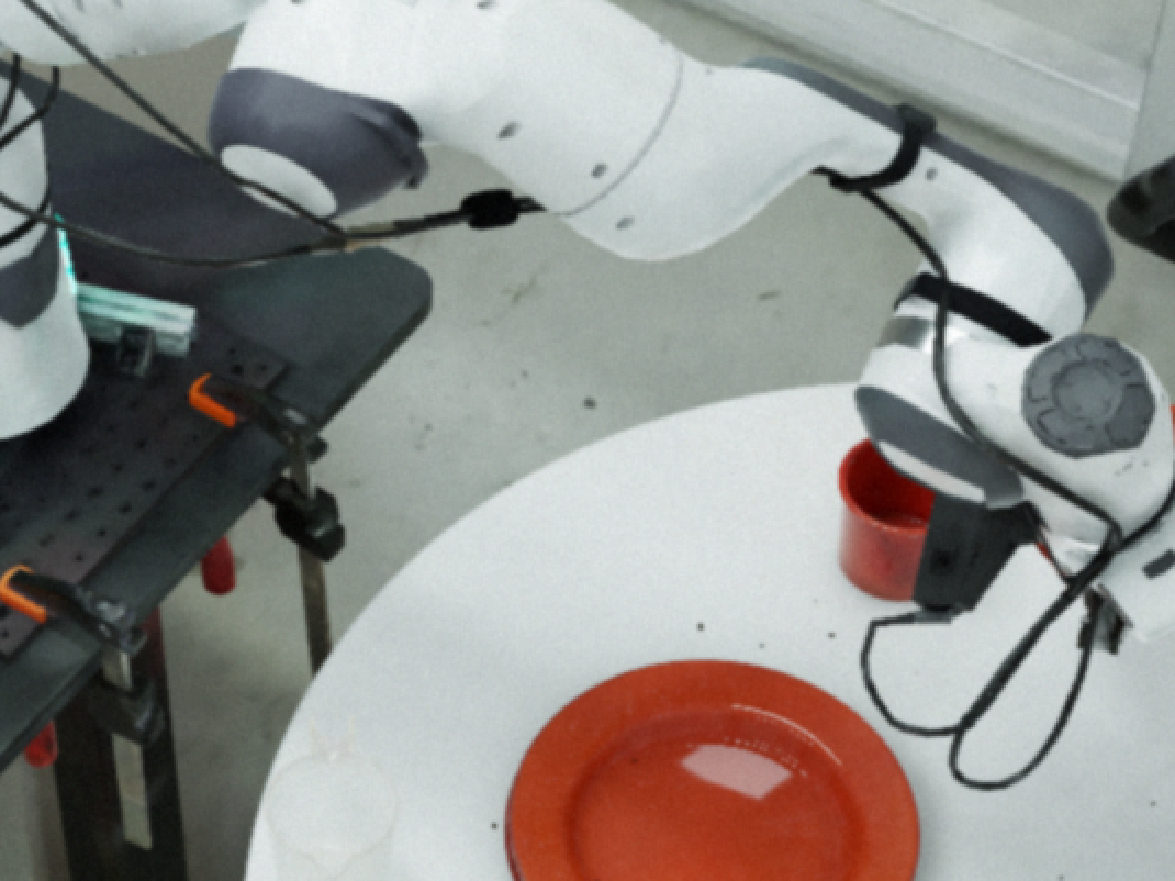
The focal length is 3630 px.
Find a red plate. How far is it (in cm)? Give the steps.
Location: (754, 864)
Endpoints: (510, 829), (919, 829)
Size in pixels = 919 - 510 = 409 px
Physical size ≈ 25.8 cm
Depth = focal length · physical size / size in pixels = 3630 · 25.8 / 409 = 229.0 cm
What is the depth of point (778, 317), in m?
3.62
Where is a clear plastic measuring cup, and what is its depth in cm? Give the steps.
Location: (326, 835)
Endpoints: (265, 820), (396, 820)
Size in pixels = 396 - 265 = 131 px
Physical size ≈ 8.2 cm
Depth = focal length · physical size / size in pixels = 3630 · 8.2 / 131 = 227.2 cm
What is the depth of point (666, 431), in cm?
254.1
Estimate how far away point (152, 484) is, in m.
2.39
